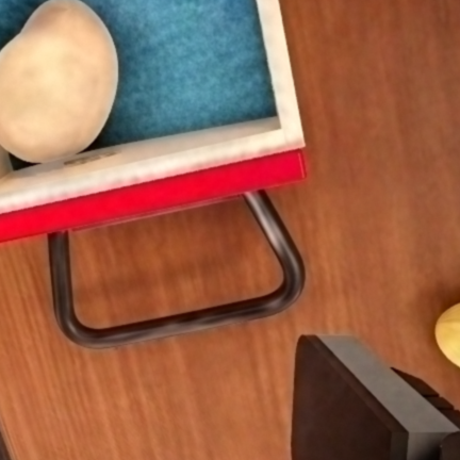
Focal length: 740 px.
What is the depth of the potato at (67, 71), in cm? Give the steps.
Real size ≈ 5.1 cm
Endpoints: (3, 146), (106, 27)
Apparent size = √((106 - 3)² + (146 - 27)²) = 157 px
Depth = focal length · real size / apparent size = 740 · 5.1 / 157 = 24.0 cm
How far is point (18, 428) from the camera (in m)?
0.368
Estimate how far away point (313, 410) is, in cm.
9.6
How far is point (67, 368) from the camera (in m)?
0.351
